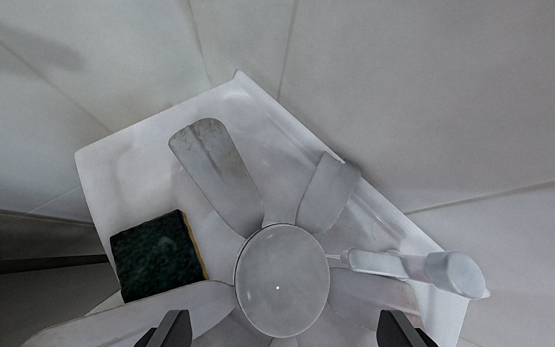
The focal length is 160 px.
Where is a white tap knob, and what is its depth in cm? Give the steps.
Location: (450, 269)
Endpoints: (449, 292), (462, 252)
Size in pixels = √((462 - 449)² + (292 - 252)²) = 42 px
Physical size ≈ 4.1 cm
Distance from the camera = focal length · physical size / size in pixels = 160 · 4.1 / 42 = 15.6 cm
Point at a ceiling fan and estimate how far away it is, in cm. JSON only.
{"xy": [290, 257], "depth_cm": 14.3}
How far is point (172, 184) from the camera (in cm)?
23.1
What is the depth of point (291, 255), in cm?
14.4
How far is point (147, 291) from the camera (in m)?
0.16
